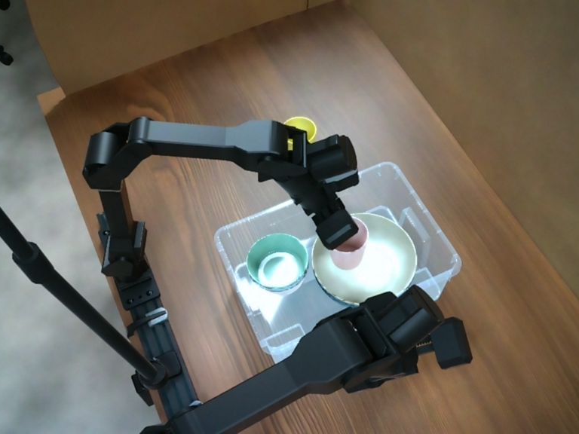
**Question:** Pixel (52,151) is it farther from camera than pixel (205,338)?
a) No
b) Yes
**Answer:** b

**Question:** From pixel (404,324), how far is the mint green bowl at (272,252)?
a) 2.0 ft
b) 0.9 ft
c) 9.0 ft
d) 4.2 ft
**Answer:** a

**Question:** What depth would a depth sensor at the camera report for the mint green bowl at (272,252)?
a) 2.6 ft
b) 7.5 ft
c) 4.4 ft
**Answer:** c

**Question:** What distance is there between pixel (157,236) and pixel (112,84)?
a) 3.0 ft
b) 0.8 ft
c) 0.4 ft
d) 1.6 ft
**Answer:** d

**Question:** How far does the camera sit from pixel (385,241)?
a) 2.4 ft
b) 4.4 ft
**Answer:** b

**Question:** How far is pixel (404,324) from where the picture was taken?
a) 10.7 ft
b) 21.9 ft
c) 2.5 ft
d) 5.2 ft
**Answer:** c

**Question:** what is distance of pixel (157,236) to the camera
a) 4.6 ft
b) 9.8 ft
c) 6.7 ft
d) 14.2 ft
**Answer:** a

